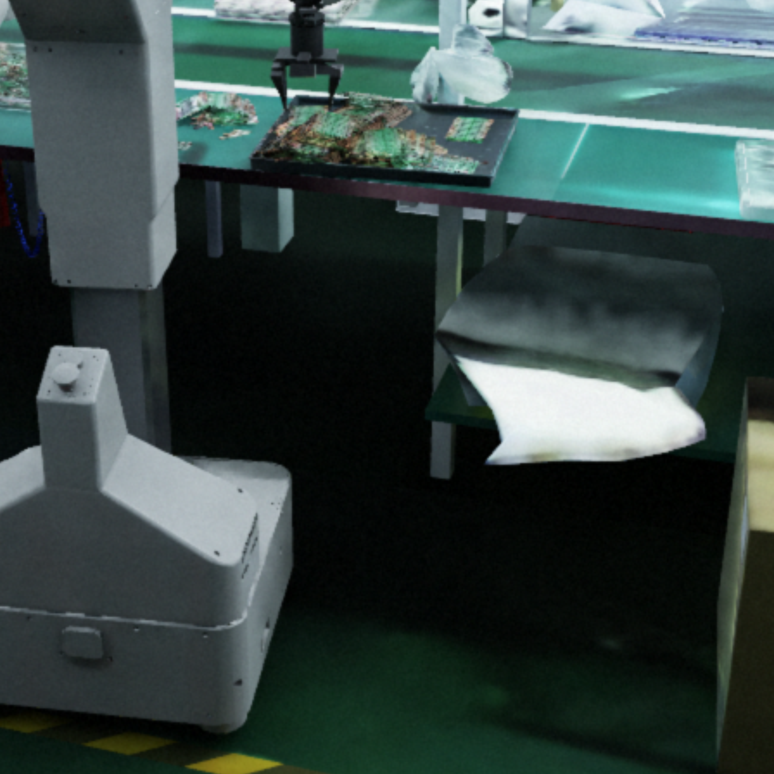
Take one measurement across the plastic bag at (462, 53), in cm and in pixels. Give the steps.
Actual size ≈ 12.4 cm
Endpoints: (462, 24), (462, 94)
Size in the image = 94 − 24 = 70 px
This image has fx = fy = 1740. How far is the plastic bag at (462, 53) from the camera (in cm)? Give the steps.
Depth = focal length × actual size ÷ size in the image = 1740 × 12.4 ÷ 70 = 308.2 cm
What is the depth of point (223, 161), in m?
2.911
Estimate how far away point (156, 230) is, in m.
2.640
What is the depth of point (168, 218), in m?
2.713
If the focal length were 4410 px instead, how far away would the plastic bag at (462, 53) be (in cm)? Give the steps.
Depth = focal length × actual size ÷ size in the image = 4410 × 12.4 ÷ 70 = 781.2 cm
